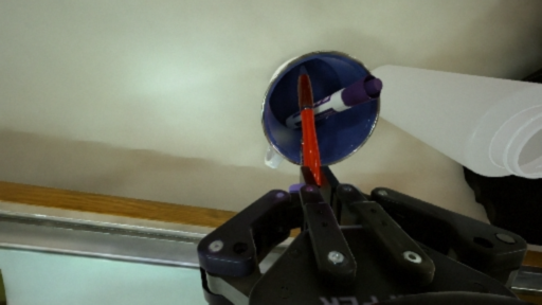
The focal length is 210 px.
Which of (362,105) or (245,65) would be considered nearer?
(362,105)

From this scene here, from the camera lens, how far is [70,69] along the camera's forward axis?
234 millimetres

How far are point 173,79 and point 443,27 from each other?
0.300 m

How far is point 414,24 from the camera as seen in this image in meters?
0.221

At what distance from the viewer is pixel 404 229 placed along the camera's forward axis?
0.386 feet

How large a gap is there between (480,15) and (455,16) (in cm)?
2.5

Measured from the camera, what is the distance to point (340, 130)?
0.724 ft

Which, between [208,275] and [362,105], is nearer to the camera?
[208,275]

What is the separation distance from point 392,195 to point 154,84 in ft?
0.852

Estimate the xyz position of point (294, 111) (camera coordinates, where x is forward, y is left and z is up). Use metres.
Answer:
(0.257, -0.029, 0.050)

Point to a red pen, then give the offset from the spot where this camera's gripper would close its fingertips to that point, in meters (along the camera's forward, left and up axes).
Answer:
[309, 147], offset (0.002, 0.003, 0.024)

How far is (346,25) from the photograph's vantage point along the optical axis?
22.1cm

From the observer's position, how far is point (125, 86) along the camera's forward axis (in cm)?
24.3

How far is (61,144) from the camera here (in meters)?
0.273

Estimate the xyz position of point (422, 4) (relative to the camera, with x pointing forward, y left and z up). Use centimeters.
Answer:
(21.4, -15.5, 15.0)

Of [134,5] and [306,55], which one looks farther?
[134,5]

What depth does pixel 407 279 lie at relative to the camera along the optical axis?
6.7 cm

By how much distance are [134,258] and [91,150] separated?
181 mm

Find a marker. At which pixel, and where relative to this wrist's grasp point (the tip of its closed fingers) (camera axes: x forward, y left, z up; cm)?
[332, 104], offset (0.7, -1.8, 6.1)
